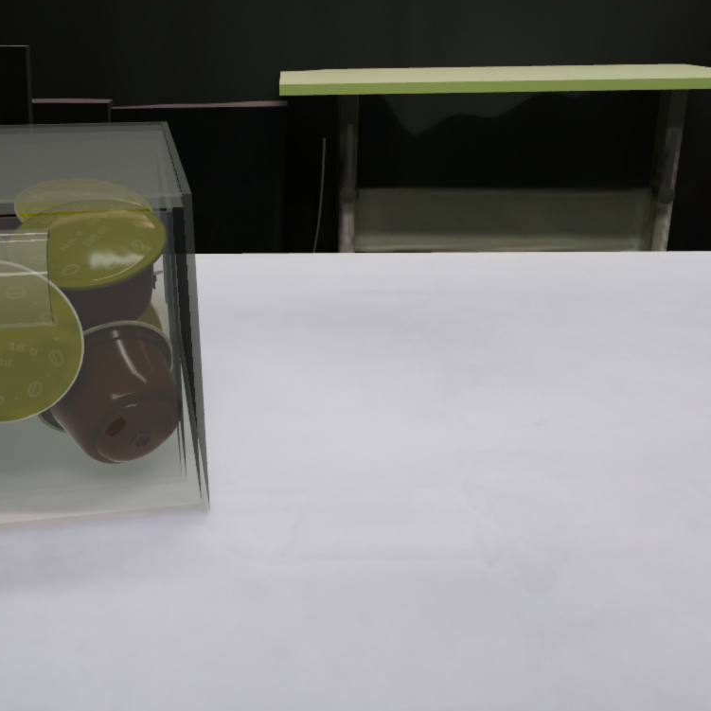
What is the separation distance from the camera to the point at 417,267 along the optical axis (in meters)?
0.587

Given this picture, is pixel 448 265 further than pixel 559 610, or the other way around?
pixel 448 265

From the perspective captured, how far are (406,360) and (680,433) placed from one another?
13.3cm

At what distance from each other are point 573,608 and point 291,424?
0.149 metres

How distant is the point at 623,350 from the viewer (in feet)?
1.462

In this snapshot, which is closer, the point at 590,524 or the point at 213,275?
the point at 590,524

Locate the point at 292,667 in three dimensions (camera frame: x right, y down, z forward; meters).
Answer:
(-0.017, 0.084, 0.220)

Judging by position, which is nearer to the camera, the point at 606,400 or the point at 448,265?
the point at 606,400

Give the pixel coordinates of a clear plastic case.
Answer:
(21, 162)

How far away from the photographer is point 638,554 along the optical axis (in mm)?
275

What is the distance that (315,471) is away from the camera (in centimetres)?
31.9

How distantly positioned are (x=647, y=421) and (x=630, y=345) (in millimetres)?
95

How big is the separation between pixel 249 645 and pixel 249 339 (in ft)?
0.791

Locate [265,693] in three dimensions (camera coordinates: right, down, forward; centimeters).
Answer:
(-2.3, 8.7, 21.1)

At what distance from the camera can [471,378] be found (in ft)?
1.336

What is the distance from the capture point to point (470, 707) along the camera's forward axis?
0.209 metres

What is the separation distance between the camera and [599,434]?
35.5 centimetres

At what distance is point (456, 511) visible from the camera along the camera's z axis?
0.295 metres
